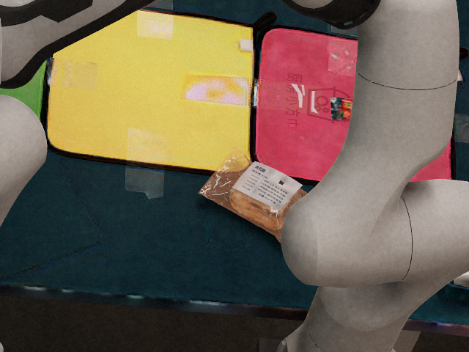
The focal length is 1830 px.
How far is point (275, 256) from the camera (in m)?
2.437
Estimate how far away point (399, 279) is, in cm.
203.4
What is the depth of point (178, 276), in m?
2.386
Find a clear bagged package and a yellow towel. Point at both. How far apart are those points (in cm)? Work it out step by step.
Clear bagged package: at (245, 180), depth ≈ 244.9 cm
Yellow towel: at (168, 83), depth ≈ 258.5 cm
Gap across the image ≈ 17.4 cm
Depth gap = 258.5 − 244.9 = 13.6 cm
Straight-line distance = √(gap across the image² + depth gap²) = √(17.4² + 13.6²) = 22.1 cm
